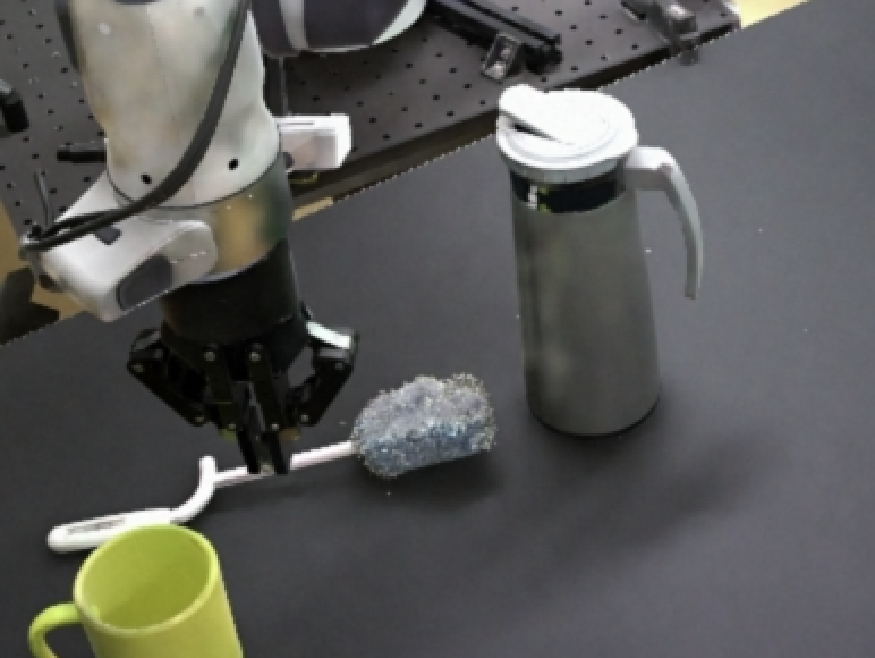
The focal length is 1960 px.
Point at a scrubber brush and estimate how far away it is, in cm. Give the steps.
Location: (443, 429)
Opposite edges: (378, 395), (402, 473)
Span in the image = sqrt((402 - 378)**2 + (473 - 395)**2) = 82 px
Real span ~ 5.6 cm
Depth = focal length * real span / span in the image = 1960 * 5.6 / 82 = 133.9 cm
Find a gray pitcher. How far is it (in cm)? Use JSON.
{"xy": [604, 370], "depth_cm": 131.3}
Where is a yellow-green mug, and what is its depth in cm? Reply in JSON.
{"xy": [173, 622], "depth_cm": 114.4}
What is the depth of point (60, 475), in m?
1.386
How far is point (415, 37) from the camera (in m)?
1.780
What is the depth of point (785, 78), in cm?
166.5
